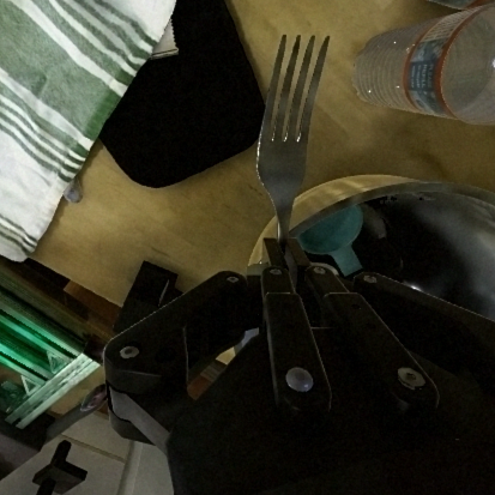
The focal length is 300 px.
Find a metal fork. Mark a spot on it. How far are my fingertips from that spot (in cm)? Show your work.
Where the fingertips would meet: at (280, 254), depth ~ 17.0 cm
Metal fork: at (288, 173), depth ~ 16.0 cm
Ahead = object depth - fingertip depth = 16.0 - 17.0 = -1.0 cm
Right of the fingertips ~ 0.4 cm
Down from the fingertips ~ -4.4 cm
Straight-line distance = sqrt(ahead**2 + right**2 + down**2) = sqrt((-1.0)**2 + 0.4**2 + (-4.4)**2) = 4.5 cm
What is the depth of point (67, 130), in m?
0.295
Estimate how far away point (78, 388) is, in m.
0.576
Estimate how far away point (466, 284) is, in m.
0.308
